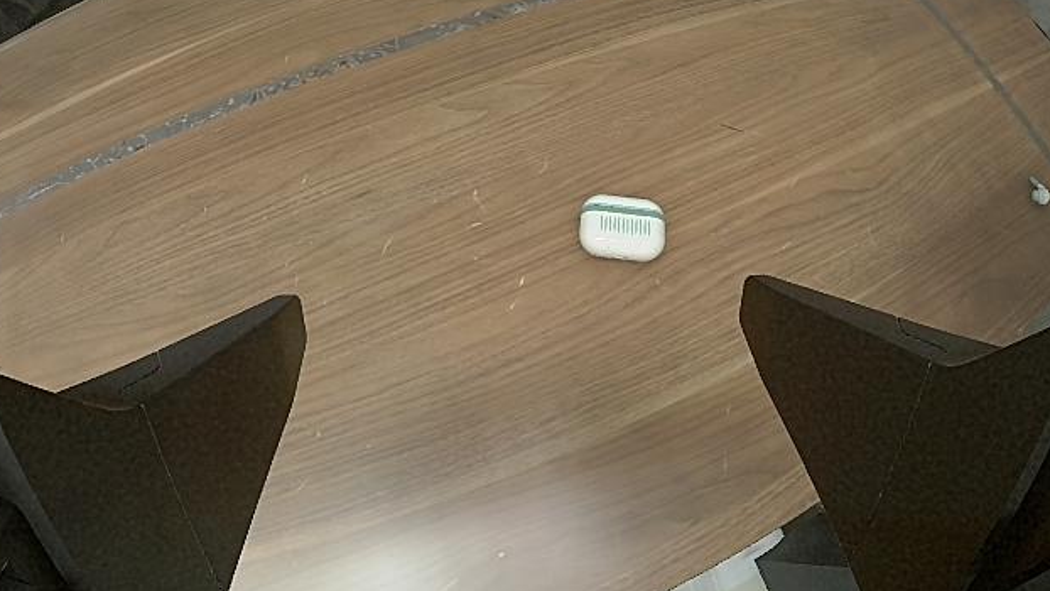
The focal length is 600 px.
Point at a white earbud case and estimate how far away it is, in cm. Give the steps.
Location: (618, 216)
Edge pixels: (579, 223), (664, 232)
Size in the image = sqrt((664 - 579)**2 + (232 - 223)**2) = 85 px
Physical size ~ 5.9 cm
Depth = focal length * physical size / size in the image = 600 * 5.9 / 85 = 41.6 cm
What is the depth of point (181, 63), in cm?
52.1
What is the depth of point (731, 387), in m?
0.359
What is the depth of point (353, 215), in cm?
43.3
